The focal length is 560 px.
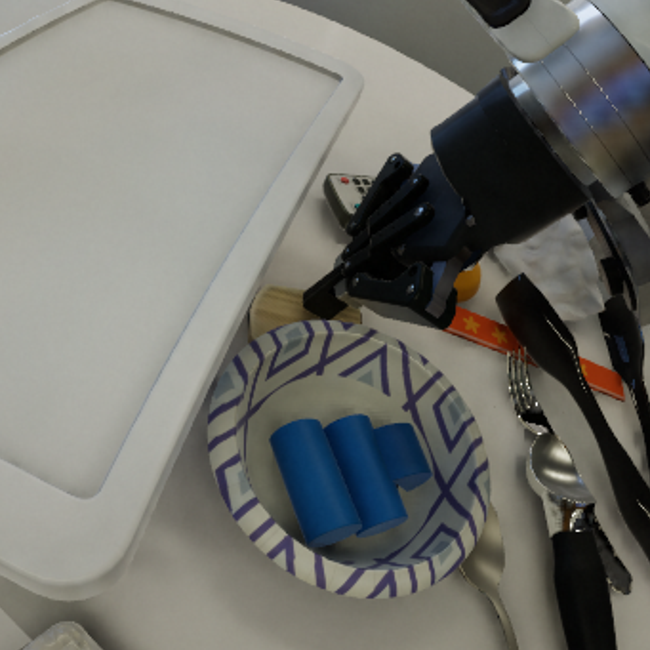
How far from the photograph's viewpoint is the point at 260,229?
0.676 ft

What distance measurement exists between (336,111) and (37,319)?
195 mm

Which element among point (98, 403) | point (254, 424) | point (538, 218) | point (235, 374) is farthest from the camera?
point (254, 424)

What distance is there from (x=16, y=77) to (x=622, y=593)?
0.47 m

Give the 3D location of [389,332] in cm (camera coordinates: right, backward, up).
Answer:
(4.3, -37.1, -0.5)

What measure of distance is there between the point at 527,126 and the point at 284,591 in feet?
0.78

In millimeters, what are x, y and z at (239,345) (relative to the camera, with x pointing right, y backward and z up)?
(-50, -323, -12)

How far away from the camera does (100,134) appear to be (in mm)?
219

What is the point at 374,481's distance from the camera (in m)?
0.26

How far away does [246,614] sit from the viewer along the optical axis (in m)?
0.23

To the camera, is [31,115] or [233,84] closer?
[31,115]

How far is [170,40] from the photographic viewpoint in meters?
0.29

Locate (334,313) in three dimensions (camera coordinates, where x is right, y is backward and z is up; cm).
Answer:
(0.6, -34.0, 0.7)

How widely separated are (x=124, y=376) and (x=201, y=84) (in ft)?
0.59

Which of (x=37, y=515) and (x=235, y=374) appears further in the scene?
(x=235, y=374)

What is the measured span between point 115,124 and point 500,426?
0.960 feet

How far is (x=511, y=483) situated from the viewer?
0.33 meters

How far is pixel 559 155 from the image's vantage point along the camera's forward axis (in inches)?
8.65

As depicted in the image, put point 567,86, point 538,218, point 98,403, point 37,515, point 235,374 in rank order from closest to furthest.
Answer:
point 37,515 → point 98,403 → point 567,86 → point 538,218 → point 235,374

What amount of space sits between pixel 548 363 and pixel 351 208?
182 millimetres

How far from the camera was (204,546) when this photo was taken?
24.4 centimetres

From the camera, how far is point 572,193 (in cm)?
22.7

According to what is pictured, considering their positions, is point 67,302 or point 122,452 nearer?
point 122,452
